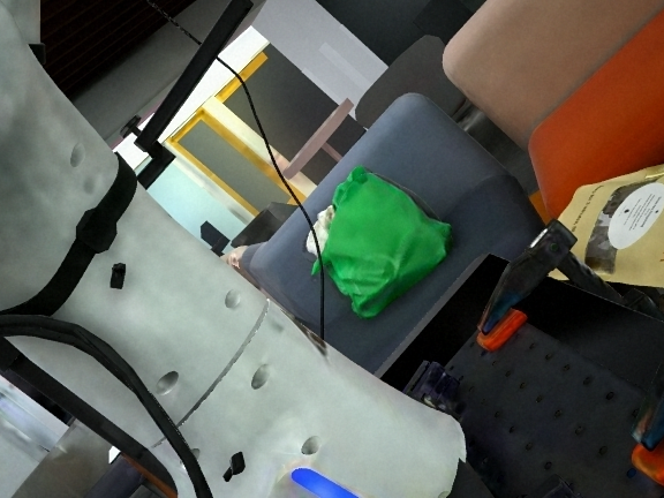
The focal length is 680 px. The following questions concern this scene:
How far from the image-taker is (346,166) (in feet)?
6.78

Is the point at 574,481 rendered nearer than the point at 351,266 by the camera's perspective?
Yes

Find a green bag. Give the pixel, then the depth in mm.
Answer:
(362, 253), 1881 mm

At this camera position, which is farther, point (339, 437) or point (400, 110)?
point (400, 110)

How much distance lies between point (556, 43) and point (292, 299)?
1.09 metres

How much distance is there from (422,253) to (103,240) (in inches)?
58.64

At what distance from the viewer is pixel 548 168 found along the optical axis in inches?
63.31

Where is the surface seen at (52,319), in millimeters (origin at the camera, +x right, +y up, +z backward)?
(-130, -33, -309)

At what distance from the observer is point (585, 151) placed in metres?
1.50

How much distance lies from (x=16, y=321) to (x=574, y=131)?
5.075 ft

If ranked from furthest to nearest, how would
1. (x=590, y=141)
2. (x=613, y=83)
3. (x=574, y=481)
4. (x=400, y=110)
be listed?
(x=400, y=110)
(x=613, y=83)
(x=590, y=141)
(x=574, y=481)

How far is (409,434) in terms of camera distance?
14.89 inches

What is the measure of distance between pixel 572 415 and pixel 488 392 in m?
0.10

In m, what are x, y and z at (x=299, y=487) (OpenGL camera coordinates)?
(-0.017, -0.120, -0.339)

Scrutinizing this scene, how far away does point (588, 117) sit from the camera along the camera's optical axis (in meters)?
1.63

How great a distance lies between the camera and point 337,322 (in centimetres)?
221.5

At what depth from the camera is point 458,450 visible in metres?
0.39

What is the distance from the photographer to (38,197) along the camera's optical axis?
0.994ft
